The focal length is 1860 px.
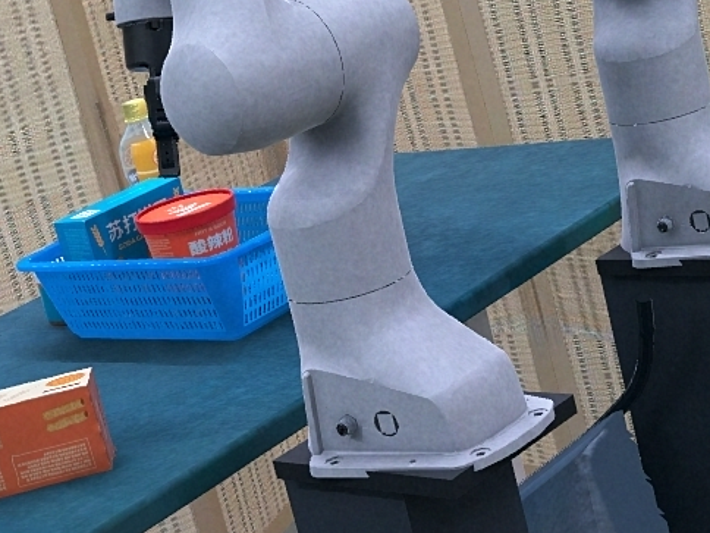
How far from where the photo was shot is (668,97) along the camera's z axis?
187.5 centimetres

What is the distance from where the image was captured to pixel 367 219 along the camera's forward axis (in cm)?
153.1

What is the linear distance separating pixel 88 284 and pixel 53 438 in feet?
1.413

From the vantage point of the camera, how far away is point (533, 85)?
3006 mm

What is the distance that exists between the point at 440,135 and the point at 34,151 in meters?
0.692

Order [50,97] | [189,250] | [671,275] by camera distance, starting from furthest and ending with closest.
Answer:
[50,97], [189,250], [671,275]

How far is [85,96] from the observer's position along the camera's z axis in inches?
116.09

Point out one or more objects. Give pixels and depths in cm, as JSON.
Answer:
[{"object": "blue basket", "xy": [157, 322], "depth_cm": 209.7}]

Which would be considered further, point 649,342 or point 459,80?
point 459,80

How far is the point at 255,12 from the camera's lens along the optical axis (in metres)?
1.469

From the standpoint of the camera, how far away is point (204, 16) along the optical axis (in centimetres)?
147.0

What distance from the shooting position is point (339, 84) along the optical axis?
151.0 cm

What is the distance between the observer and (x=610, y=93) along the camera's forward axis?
74.97 inches

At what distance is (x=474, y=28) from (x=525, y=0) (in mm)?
102

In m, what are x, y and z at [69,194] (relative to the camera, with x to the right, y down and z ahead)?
(-0.452, -0.114, 2.949)

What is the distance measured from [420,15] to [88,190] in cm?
61.9

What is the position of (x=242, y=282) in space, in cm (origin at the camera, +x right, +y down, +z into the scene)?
(-12.1, 1.7, 201.7)

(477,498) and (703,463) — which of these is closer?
(477,498)
